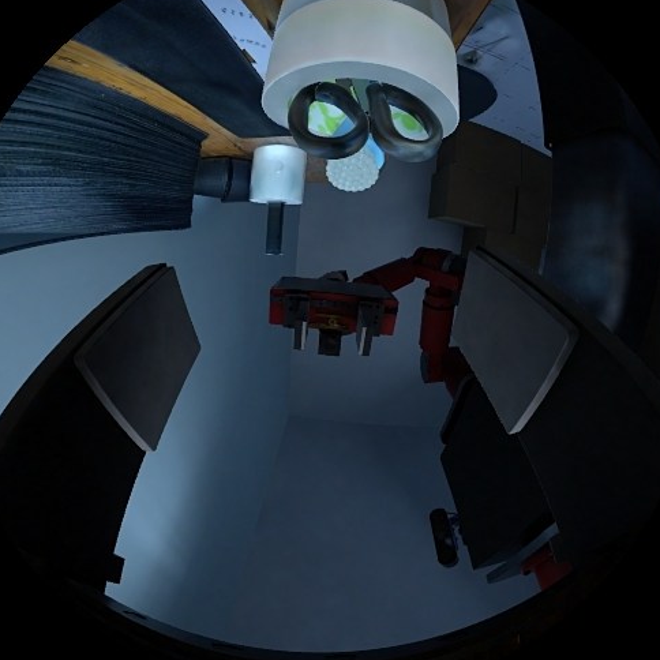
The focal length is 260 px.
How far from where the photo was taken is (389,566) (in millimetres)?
1200

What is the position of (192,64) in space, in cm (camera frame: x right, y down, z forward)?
(-11.7, -22.9, 11.9)

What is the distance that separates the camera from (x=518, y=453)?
269 millimetres

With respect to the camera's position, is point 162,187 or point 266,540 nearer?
point 162,187

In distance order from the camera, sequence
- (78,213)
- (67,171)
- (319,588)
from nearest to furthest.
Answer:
(67,171)
(78,213)
(319,588)

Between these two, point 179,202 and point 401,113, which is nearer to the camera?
point 401,113

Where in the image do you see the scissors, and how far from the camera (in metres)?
[370, 100], 0.078 metres

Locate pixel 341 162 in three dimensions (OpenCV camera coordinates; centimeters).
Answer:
(0.7, -9.8, 13.3)

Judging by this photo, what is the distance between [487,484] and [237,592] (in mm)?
1649

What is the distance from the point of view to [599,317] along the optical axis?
179 millimetres

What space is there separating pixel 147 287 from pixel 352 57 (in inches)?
4.01

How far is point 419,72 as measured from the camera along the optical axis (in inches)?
2.40

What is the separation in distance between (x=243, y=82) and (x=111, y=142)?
0.494ft

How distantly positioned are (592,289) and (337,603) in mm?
1844

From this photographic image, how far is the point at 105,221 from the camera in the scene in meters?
0.19

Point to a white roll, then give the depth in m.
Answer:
[422,66], 0.060 m

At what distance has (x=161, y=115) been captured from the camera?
19.9cm

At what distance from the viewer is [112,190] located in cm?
18.1

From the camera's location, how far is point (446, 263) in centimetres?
52.0
